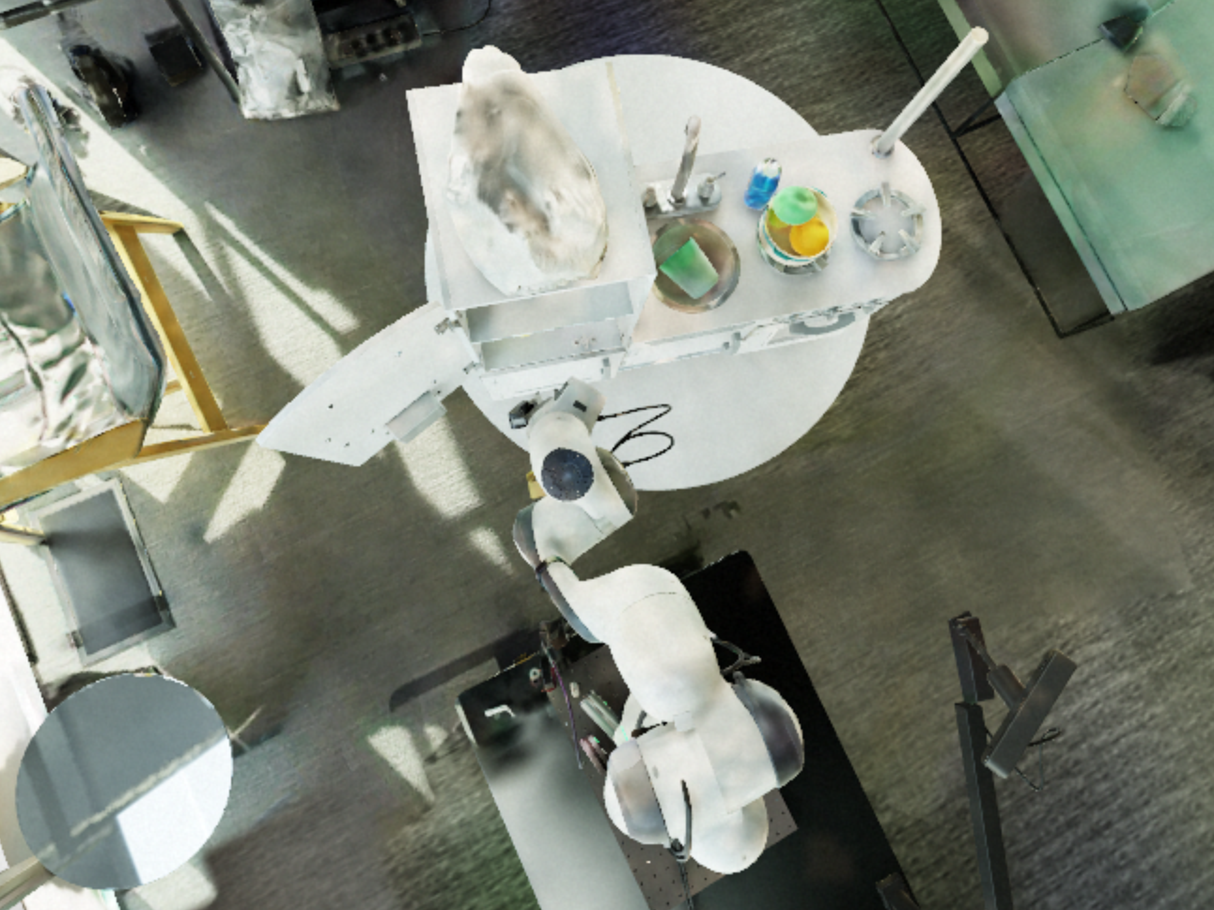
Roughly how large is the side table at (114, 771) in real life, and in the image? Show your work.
Actual size ≈ 45.7 cm
Edges: (52, 709), (195, 852)
Size in pixels = √((195 - 52)² + (852 - 709)²) = 202 px
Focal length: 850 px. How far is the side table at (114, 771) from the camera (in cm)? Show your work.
Distance = focal length × actual size / size in pixels = 850 × 45.7 / 202 = 192.3 cm
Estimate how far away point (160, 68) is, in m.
2.539
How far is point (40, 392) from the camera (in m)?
2.003
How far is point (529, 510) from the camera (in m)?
1.188
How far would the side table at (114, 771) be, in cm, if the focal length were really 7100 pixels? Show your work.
Distance = focal length × actual size / size in pixels = 7100 × 45.7 / 202 = 1606.3 cm
